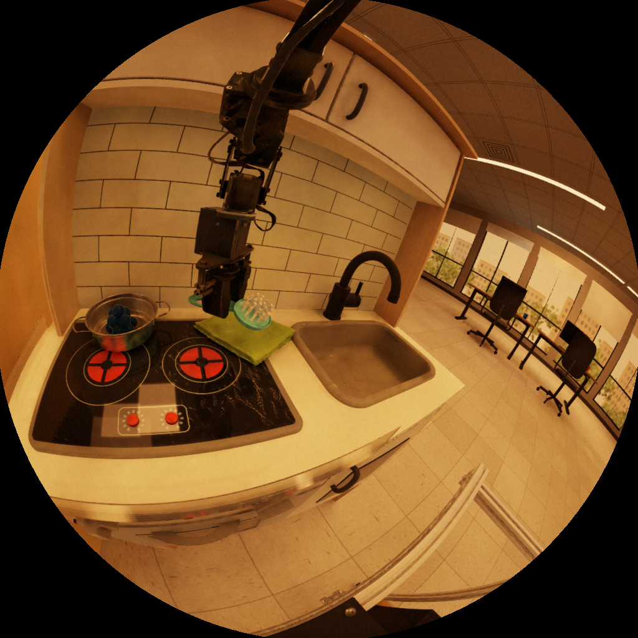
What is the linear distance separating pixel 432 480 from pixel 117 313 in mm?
1285

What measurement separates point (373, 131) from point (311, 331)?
32.3 cm

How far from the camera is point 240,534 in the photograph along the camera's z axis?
0.442 metres

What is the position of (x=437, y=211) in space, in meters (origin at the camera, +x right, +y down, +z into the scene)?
(0.240, -0.219, 0.372)

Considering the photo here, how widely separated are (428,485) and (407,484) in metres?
0.125

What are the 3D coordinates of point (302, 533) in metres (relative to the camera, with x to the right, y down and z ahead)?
(-0.056, 0.732, 0.506)

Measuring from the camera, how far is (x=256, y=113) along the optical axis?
82 millimetres

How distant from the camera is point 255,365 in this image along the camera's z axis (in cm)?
24.2

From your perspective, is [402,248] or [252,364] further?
[402,248]

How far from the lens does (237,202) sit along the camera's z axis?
0.170m

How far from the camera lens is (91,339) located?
0.167 m

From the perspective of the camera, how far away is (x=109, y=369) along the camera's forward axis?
0.152 m

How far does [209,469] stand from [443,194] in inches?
20.71

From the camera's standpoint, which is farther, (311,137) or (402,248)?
(402,248)

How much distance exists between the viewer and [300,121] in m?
0.181

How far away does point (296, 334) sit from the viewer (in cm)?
32.6

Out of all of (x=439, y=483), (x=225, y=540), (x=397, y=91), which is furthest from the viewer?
(x=439, y=483)

